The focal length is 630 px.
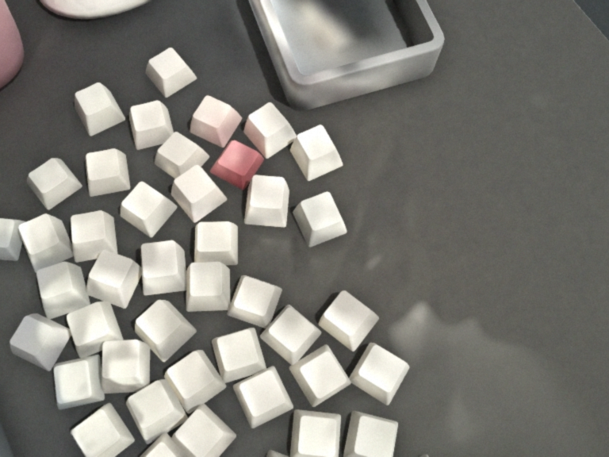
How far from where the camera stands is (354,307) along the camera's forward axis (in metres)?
0.26

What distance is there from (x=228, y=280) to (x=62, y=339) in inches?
2.82

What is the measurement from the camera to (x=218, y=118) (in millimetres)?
282

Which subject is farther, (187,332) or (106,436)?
(187,332)

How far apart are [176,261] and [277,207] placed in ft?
0.16

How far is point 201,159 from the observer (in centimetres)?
28.3

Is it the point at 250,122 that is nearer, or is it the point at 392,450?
the point at 392,450

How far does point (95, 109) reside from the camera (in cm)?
28.2

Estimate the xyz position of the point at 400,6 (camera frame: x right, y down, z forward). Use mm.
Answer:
(48, -110, 314)

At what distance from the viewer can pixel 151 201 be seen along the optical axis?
0.875 feet

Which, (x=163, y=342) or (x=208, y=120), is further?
(x=208, y=120)

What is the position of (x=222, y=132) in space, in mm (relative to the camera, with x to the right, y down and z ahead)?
(-37, -44, 284)

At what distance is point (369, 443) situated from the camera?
236mm

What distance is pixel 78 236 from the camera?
0.26 meters

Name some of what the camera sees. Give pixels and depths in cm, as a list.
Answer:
- keycap (264,389): 24.2 cm

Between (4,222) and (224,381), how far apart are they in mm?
116

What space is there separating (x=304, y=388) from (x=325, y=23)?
7.02 inches

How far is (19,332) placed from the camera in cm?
24.6
